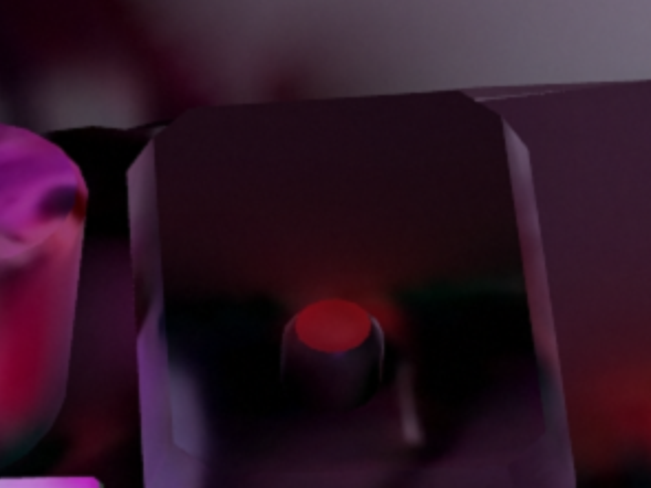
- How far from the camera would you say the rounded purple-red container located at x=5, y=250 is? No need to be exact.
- 5 ft.
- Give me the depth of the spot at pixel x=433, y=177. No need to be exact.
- 5 ft.
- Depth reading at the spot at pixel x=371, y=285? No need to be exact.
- 5 ft.
